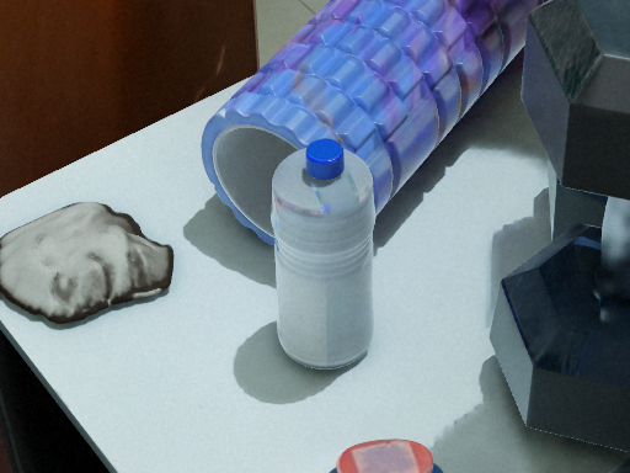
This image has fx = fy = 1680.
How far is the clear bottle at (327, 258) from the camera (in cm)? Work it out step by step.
Physical size ≈ 6.4 cm
Endpoints: (275, 258), (372, 258)
Size in pixels = 372 − 275 = 97 px
Depth = focal length × physical size / size in pixels = 1680 × 6.4 / 97 = 110.8 cm
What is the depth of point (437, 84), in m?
1.222
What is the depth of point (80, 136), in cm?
155.8
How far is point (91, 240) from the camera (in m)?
1.219
